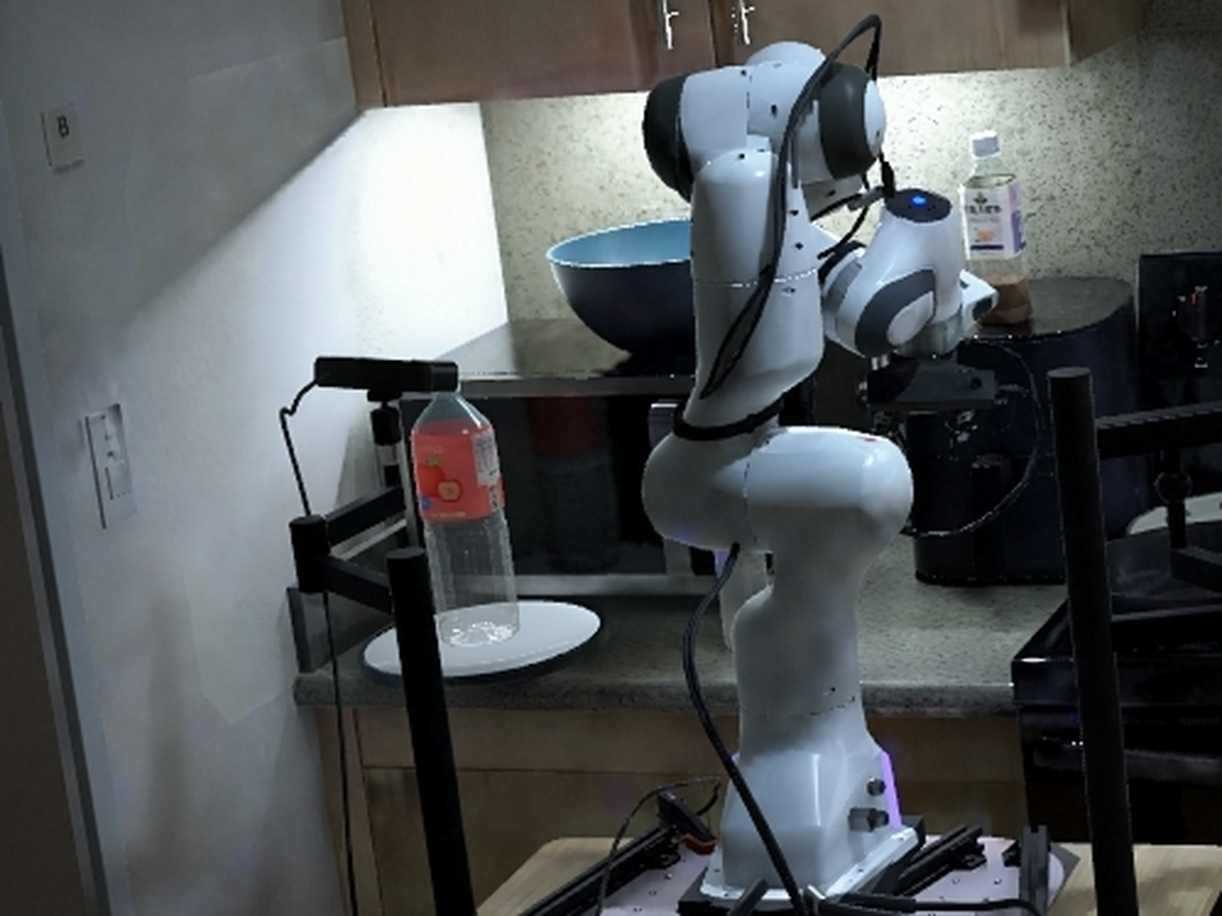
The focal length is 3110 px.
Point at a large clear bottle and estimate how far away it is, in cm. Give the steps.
Pixel: (476, 615)
Edges: (423, 523), (504, 512)
Size in pixels = sqrt((504 - 423)^2 + (523 - 512)^2) = 82 px
Physical size: about 8.8 cm
Distance from the camera = focal length * physical size / size in pixels = 3110 * 8.8 / 82 = 333.8 cm
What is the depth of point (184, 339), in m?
3.248
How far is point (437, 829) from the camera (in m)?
2.735
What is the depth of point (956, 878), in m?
2.830
